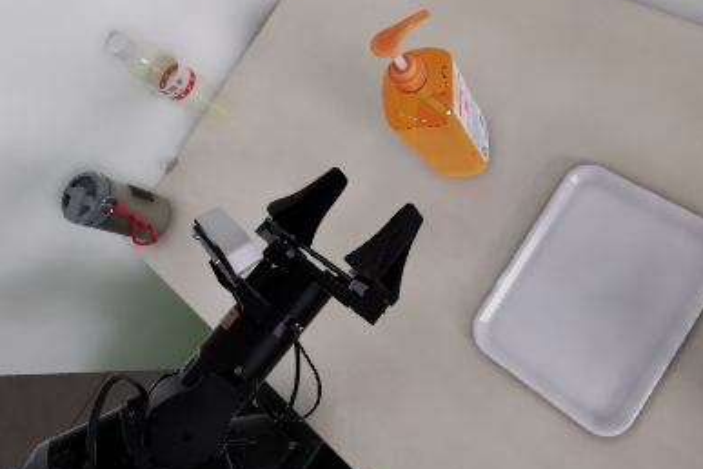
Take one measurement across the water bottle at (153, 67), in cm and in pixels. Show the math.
Actual size: about 21.4 cm
Opposite edges: (110, 38), (227, 116)
Size in pixels = sqrt((227 - 110)^2 + (116 - 38)^2) = 141 px
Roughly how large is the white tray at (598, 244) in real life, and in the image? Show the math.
Actual size: about 26.0 cm
Opposite edges: (539, 392), (661, 197)
Size in pixels = sqrt((661 - 539)^2 + (392 - 197)^2) = 230 px
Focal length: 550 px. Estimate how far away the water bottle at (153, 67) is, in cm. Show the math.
Distance = focal length * actual size / size in pixels = 550 * 21.4 / 141 = 83.5 cm
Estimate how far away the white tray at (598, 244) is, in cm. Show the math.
Distance = focal length * actual size / size in pixels = 550 * 26.0 / 230 = 62.2 cm
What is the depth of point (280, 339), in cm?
42.3
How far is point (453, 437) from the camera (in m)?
0.64
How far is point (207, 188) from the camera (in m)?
0.88
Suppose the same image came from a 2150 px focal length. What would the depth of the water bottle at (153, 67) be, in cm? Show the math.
Distance = focal length * actual size / size in pixels = 2150 * 21.4 / 141 = 326.3 cm
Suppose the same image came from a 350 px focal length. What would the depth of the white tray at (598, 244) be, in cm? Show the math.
Distance = focal length * actual size / size in pixels = 350 * 26.0 / 230 = 39.6 cm
